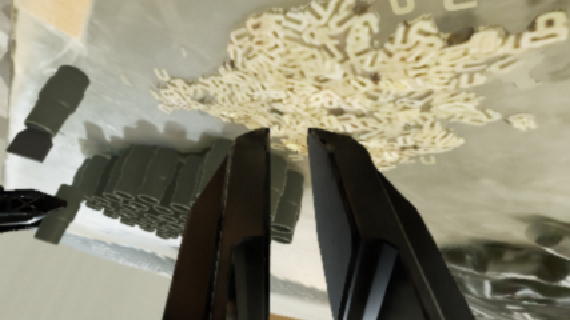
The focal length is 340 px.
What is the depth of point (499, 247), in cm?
32.3
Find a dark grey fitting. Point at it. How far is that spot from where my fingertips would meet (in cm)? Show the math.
Where the fingertips would meet: at (288, 134), depth ≈ 10.5 cm
Dark grey fitting: at (62, 83), depth ≈ 23.8 cm
Forward = object depth - fingertip depth = 23.8 - 10.5 = 13.3 cm
Right of the fingertips ≈ -14.1 cm
Down from the fingertips ≈ -3.6 cm
Total distance = √(forward² + right² + down²) = √(13.3² + (-14.1)² + (-3.6)²) = 19.7 cm
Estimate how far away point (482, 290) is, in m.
0.373
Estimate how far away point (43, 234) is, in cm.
29.4
